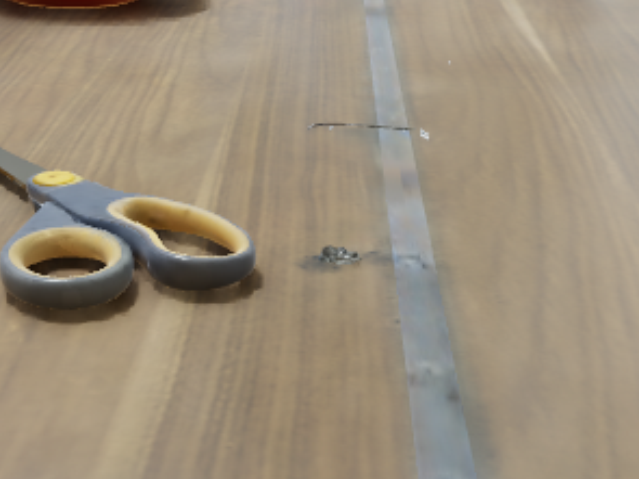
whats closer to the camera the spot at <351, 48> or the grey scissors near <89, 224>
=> the grey scissors near <89, 224>
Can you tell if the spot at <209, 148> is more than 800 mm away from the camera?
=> no
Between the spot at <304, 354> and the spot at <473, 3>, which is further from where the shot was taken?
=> the spot at <473, 3>
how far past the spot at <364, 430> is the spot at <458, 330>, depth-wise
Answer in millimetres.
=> 62 mm
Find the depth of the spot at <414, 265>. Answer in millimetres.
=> 461 mm
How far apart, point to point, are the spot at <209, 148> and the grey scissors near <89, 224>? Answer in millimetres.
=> 134 mm
